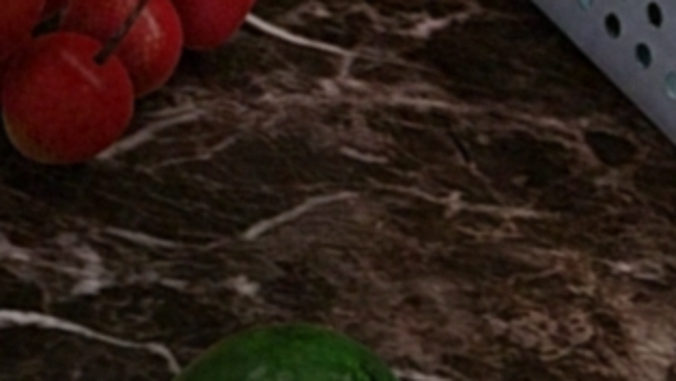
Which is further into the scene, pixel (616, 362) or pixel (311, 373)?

pixel (616, 362)

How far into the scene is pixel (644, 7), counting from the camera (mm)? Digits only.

564

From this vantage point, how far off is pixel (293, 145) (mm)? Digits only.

544

